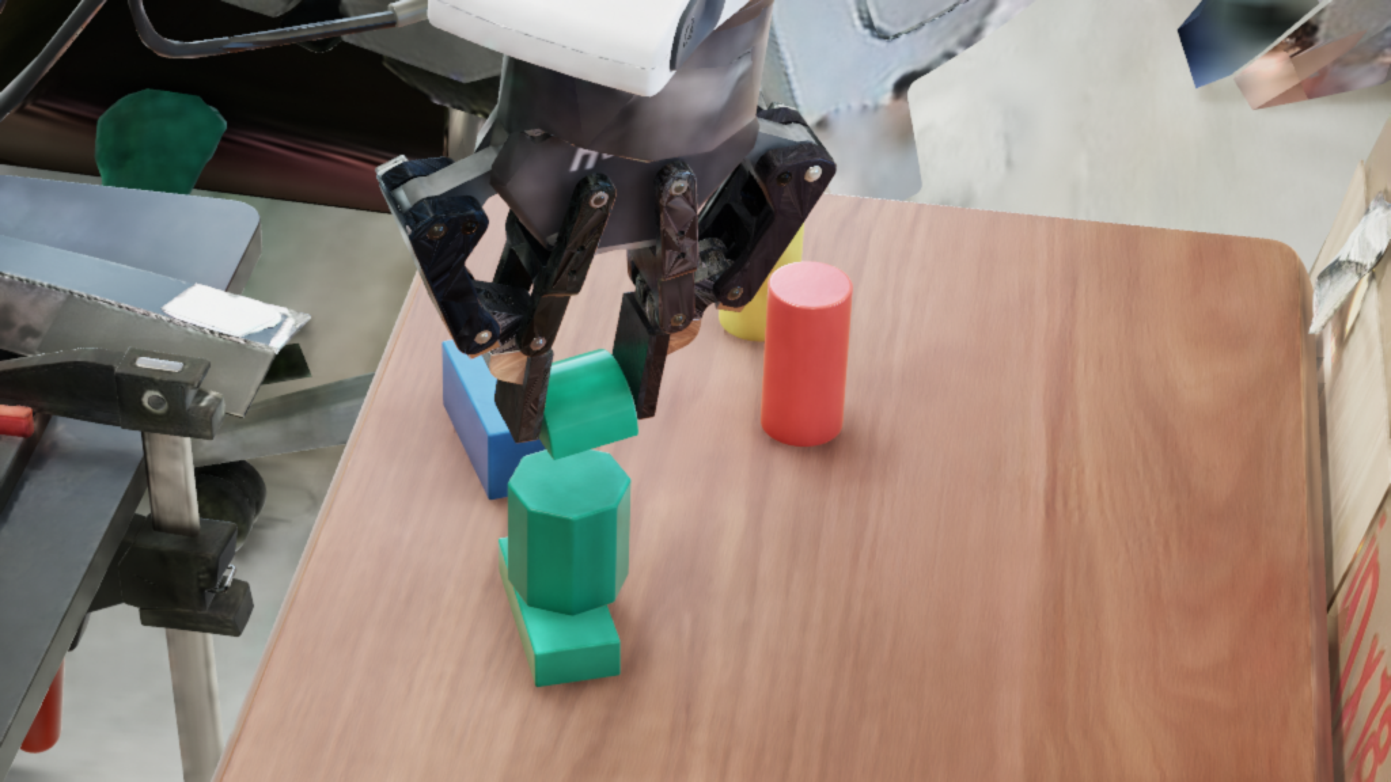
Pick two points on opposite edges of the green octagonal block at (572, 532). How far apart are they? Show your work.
Real span ~ 4.0 cm
Edge pixels: (508, 532), (629, 532)
Apparent span = 629 - 508 = 121 px
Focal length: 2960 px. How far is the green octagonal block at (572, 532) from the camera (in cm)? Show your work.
Distance = focal length * real span / apparent span = 2960 * 4.0 / 121 = 97.9 cm
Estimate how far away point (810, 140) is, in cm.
88.4
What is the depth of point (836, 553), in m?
1.012
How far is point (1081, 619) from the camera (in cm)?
98.7
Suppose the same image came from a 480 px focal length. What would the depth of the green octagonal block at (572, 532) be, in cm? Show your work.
Distance = focal length * real span / apparent span = 480 * 4.0 / 121 = 15.9 cm
